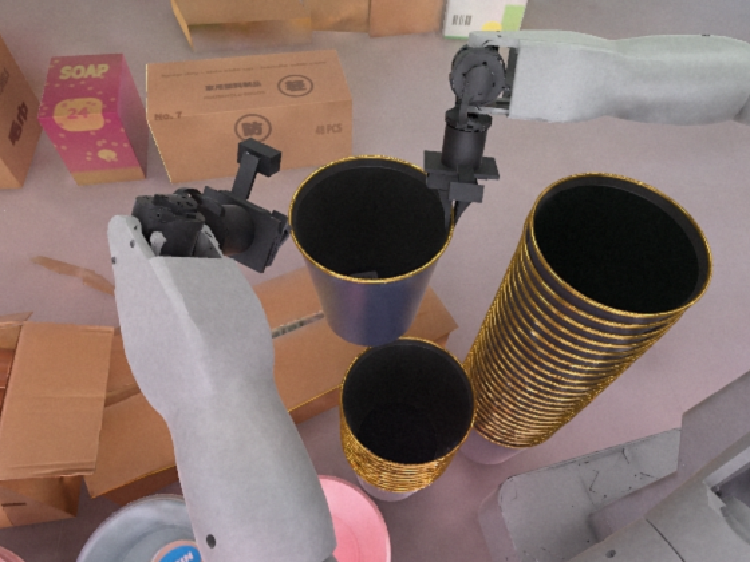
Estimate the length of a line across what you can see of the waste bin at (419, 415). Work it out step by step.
Actual size ~ 24.6 cm
Edges: (344, 423), (472, 382)
Size in the image = sqrt((472 - 344)**2 + (423 - 382)**2) = 134 px
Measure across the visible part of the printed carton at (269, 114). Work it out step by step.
Actual size ~ 62.4 cm
Edges: (148, 124), (352, 108)
Size in the image = sqrt((352 - 148)**2 + (124 - 108)**2) = 205 px
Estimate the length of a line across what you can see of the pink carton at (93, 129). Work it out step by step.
Actual size ~ 41.0 cm
Edges: (89, 54), (96, 184)
Size in the image = sqrt((96 - 89)**2 + (184 - 54)**2) = 130 px
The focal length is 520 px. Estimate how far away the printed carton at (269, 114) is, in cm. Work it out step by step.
Distance = focal length * actual size / size in the image = 520 * 62.4 / 205 = 158.3 cm
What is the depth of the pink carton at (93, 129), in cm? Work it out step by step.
Distance = focal length * actual size / size in the image = 520 * 41.0 / 130 = 164.0 cm
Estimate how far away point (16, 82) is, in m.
1.73
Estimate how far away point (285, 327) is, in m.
1.31
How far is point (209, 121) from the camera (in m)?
1.61
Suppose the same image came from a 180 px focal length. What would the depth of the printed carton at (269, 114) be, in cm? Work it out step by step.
Distance = focal length * actual size / size in the image = 180 * 62.4 / 205 = 54.8 cm
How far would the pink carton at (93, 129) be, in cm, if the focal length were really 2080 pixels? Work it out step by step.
Distance = focal length * actual size / size in the image = 2080 * 41.0 / 130 = 656.0 cm
